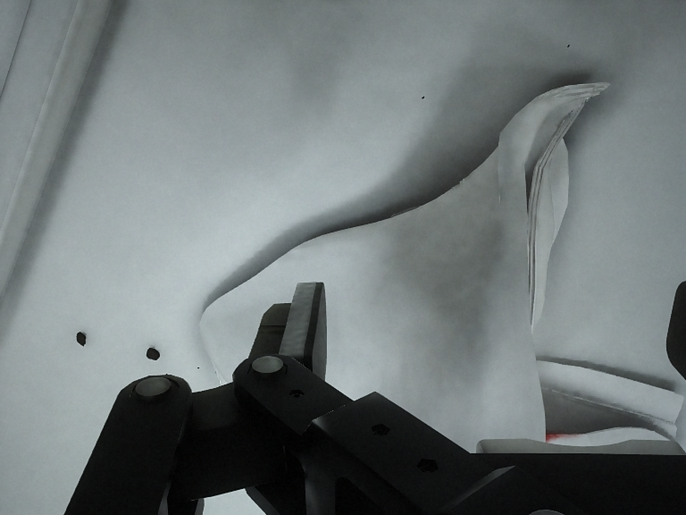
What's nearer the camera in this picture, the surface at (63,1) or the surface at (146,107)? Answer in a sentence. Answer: The surface at (63,1) is in front.
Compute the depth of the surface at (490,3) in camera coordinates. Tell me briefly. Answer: Close to 201 mm.
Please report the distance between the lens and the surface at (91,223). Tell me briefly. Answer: 233 mm from the camera.
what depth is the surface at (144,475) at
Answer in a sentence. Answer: It's roughly 88 mm from the lens.
